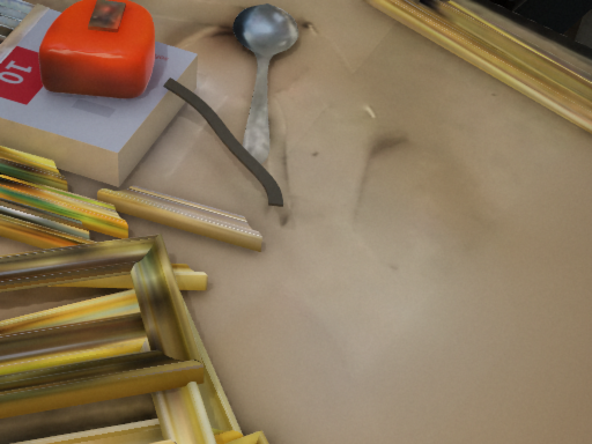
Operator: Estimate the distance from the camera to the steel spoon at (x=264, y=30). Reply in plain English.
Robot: From the lens, the steel spoon at (x=264, y=30) is about 80.4 centimetres away.
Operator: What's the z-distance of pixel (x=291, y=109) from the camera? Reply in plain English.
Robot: The camera depth at pixel (x=291, y=109) is 74.4 centimetres.
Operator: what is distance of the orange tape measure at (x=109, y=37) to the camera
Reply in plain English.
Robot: Relative to the camera, the orange tape measure at (x=109, y=37) sits at a depth of 66.9 centimetres.
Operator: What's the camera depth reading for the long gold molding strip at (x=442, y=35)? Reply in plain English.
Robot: Looking through the camera, the long gold molding strip at (x=442, y=35) is about 81.2 centimetres away.
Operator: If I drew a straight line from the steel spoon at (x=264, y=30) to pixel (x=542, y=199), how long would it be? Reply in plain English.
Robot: A string stretched from the steel spoon at (x=264, y=30) to pixel (x=542, y=199) would measure 25.9 centimetres.
